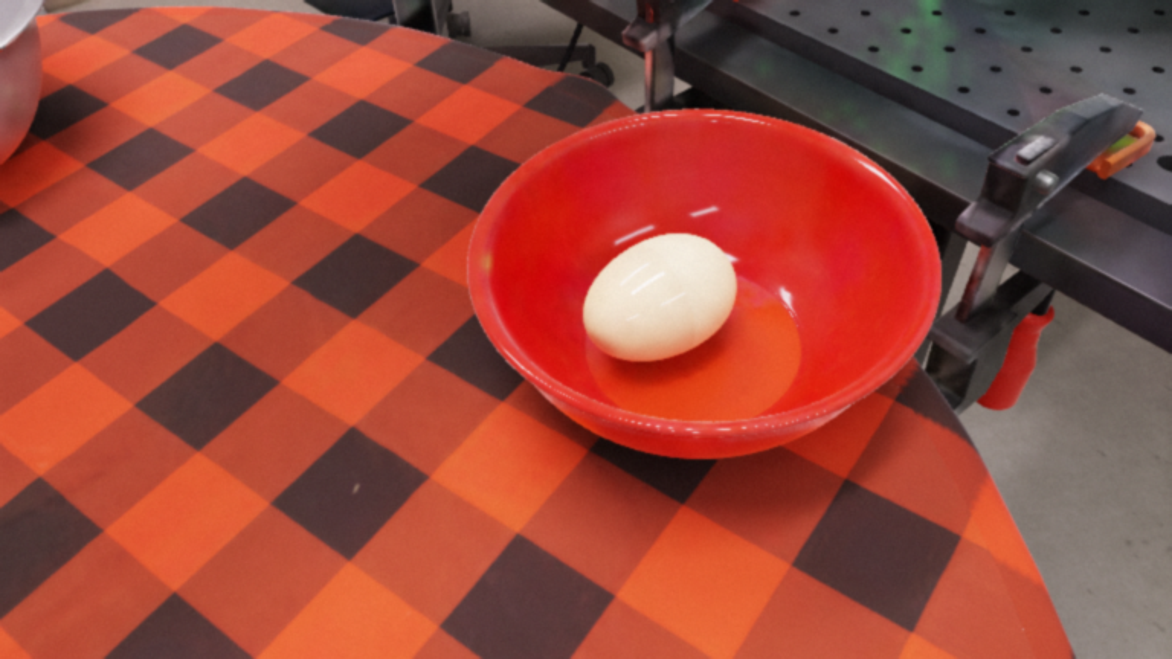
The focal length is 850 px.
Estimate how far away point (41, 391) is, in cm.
34.4
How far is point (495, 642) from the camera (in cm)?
26.5
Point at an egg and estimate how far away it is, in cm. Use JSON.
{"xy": [652, 295], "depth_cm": 30.2}
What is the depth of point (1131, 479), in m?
1.117
